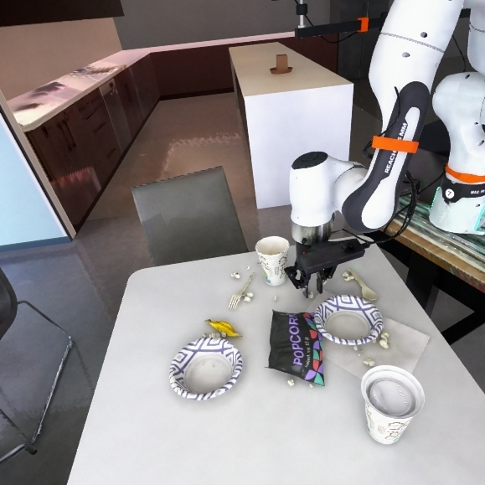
Ignore everything else; how wide is the white blue patterned bowl near column 191, row 375? In centimeters, please. Round it. -> approximately 14 cm
depth of the white blue patterned bowl near column 191, row 375
In centimeters, please. Round it. -> approximately 71 cm
Measure the white blue patterned bowl near column 191, row 375 to the black popcorn snack bag near column 303, row 350, straight line. In centimeters, please. Round it. -> approximately 25 cm
Looking at this photo, what's the depth of the paper cup near column 384, row 430? In centimeters, please. Round it. -> approximately 53 cm
depth check: the chair near column 7, row 302 vs the black popcorn snack bag near column 303, row 350, which is farther -> the chair
